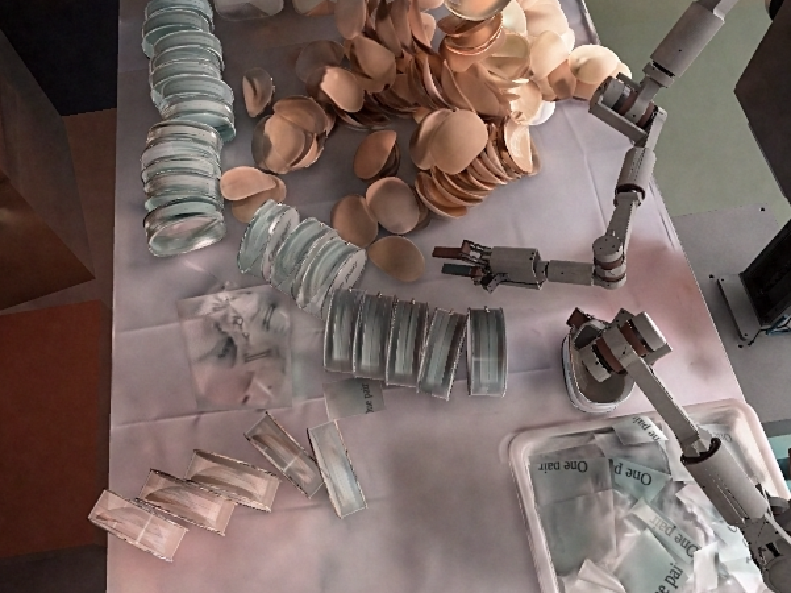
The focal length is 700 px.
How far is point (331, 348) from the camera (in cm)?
126.6
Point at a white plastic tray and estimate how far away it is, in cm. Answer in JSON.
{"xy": [558, 438], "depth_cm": 115.2}
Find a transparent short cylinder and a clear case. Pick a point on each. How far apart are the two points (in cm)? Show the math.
Transparent short cylinder: pixel (217, 509), depth ≈ 116.7 cm
Clear case: pixel (490, 341), depth ≈ 123.2 cm
Offset in the image plane ≈ 53.9 cm
Depth offset = 123.2 − 116.7 = 6.5 cm
Total distance = √(offset in the image plane² + depth offset²) = √(53.9² + 6.5²) = 54.3 cm
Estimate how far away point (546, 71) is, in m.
1.535
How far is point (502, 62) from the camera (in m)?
1.513
